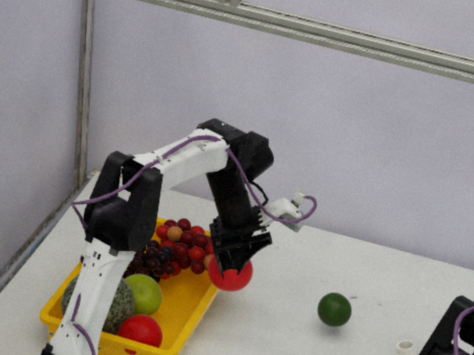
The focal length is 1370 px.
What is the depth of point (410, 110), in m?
2.571
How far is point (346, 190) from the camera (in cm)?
270.1
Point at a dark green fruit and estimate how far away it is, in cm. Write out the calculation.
Position in the image: (331, 311)
Opposite edges: (317, 310), (351, 310)
Size in pixels = 351 - 317 = 34 px
Real size ≈ 5.9 cm
Depth = focal length * real size / size in pixels = 1370 * 5.9 / 34 = 237.7 cm
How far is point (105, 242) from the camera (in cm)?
205.4
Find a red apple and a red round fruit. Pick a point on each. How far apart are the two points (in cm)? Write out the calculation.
Red apple: at (128, 330), depth ≈ 230.3 cm
Red round fruit: at (234, 281), depth ≈ 231.7 cm
Difference across the image ≈ 19.6 cm
Depth difference = 231.7 - 230.3 = 1.4 cm
Total distance = sqrt(difference across the image^2 + depth difference^2) = sqrt(19.6^2 + 1.4^2) = 19.6 cm
